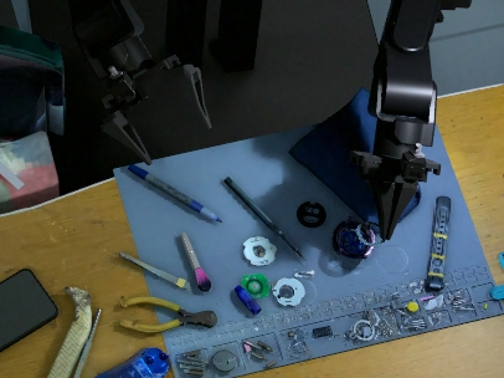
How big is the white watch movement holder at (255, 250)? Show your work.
Actual size ≈ 4.2 cm
Edge pixels: (243, 251), (276, 251)
Size in the image = 276 - 243 = 33 px
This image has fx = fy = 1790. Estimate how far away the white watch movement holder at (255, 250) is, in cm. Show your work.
Distance from the camera = focal length * actual size / size in the image = 1790 * 4.2 / 33 = 227.8 cm
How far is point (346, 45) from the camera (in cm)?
317.5
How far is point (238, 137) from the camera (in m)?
3.068
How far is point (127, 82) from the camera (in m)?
2.132
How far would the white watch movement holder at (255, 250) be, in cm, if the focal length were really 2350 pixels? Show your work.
Distance from the camera = focal length * actual size / size in the image = 2350 * 4.2 / 33 = 299.1 cm
